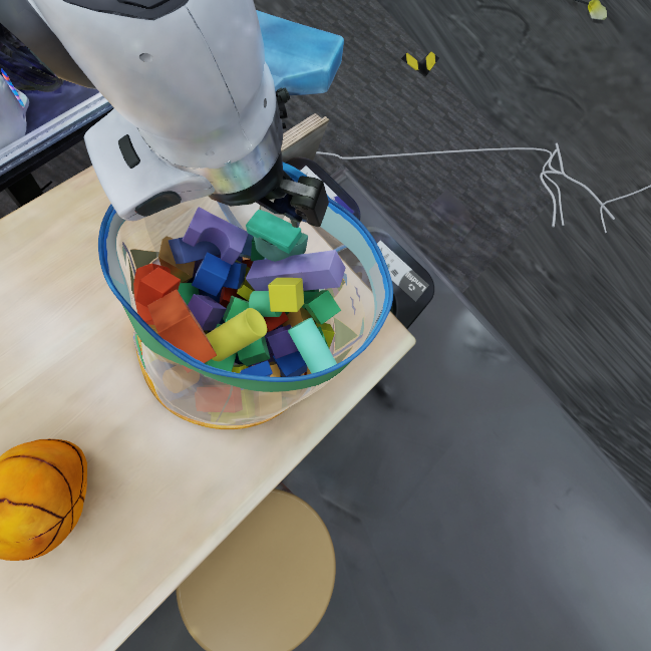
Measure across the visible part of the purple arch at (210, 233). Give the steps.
Physical size: about 7.3 cm
Edges: (190, 223), (242, 249)
Size in pixels = sqrt((242 - 190)^2 + (249 - 223)^2) = 58 px
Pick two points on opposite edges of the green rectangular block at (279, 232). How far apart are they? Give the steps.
Physical size: about 6.9 cm
Edges: (250, 218), (296, 241)
Size in pixels = sqrt((296 - 250)^2 + (241 - 218)^2) = 51 px
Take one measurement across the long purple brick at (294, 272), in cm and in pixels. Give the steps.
Physical size: about 14.0 cm
Edges: (245, 277), (345, 267)
Size in pixels = sqrt((345 - 245)^2 + (277 - 267)^2) = 100 px
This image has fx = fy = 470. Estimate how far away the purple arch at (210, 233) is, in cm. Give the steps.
Depth = focal length * physical size / size in pixels = 470 * 7.3 / 58 = 59.2 cm
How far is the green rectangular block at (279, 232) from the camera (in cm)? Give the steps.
Depth = focal length * physical size / size in pixels = 470 * 6.9 / 51 = 63.6 cm
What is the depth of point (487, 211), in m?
2.201
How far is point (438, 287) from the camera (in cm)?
202.9
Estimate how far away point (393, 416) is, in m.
1.831
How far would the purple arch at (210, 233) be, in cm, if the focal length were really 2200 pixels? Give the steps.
Depth = focal length * physical size / size in pixels = 2200 * 7.3 / 58 = 276.9 cm
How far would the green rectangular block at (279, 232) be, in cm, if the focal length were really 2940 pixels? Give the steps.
Depth = focal length * physical size / size in pixels = 2940 * 6.9 / 51 = 397.8 cm
